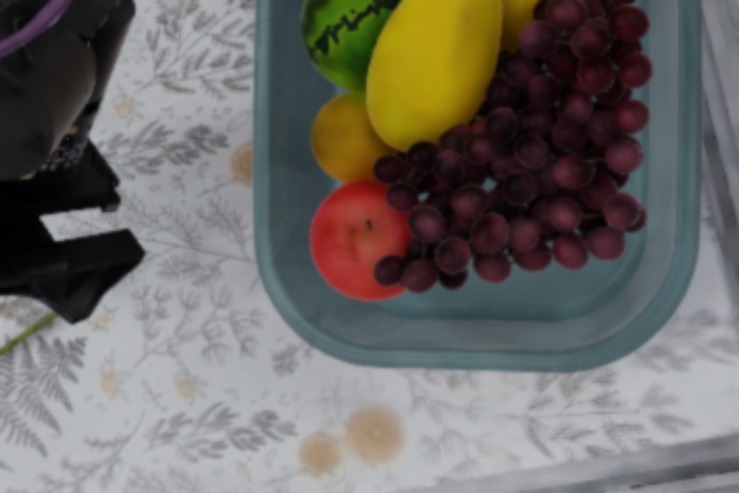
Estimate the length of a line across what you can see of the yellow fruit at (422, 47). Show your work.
Actual span ≈ 6.8 cm
Edges: (381, 31), (492, 74)
Apparent span = √((492 - 381)² + (74 - 31)²) = 119 px
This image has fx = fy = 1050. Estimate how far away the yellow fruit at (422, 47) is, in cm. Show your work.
Depth = focal length · actual span / apparent span = 1050 · 6.8 / 119 = 60.0 cm
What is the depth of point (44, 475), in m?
0.748
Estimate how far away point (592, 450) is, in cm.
65.3
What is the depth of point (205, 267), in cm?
72.8
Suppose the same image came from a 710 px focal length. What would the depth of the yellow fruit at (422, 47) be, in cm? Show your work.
Depth = focal length · actual span / apparent span = 710 · 6.8 / 119 = 40.6 cm
